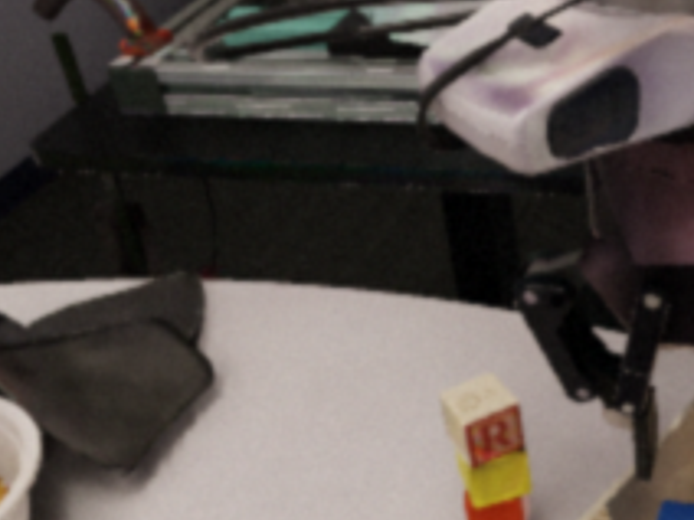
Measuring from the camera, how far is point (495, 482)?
55.9cm

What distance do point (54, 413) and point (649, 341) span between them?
370 millimetres

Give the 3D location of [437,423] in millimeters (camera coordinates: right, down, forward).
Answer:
(52, 95, 674)

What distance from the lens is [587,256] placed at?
42.8cm

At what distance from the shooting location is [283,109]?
0.832m

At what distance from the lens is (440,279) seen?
2.222 m

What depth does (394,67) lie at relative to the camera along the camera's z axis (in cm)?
79.0

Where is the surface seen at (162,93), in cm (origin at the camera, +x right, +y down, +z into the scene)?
(-12.7, -11.5, 86.8)

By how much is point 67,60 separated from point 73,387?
0.324m

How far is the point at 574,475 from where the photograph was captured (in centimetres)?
61.4

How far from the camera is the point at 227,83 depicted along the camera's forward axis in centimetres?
84.0

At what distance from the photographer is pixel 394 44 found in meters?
0.796
